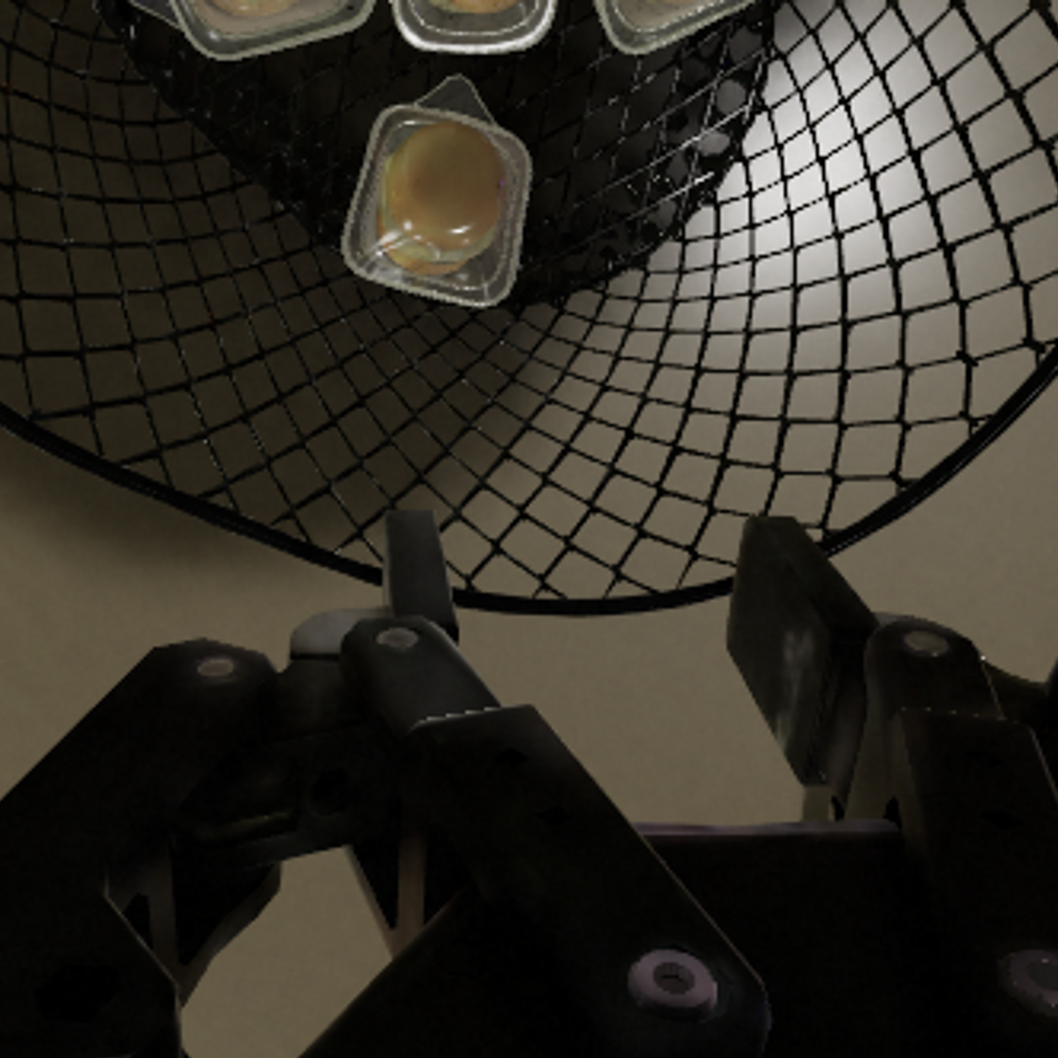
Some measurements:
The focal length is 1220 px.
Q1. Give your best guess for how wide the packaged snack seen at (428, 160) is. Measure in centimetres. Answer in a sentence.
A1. The packaged snack seen at (428, 160) is roughly 3.5 centimeters across.

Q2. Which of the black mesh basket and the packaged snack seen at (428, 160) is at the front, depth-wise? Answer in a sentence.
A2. Of the black mesh basket and the packaged snack seen at (428, 160), the lower depth value goes to the black mesh basket.

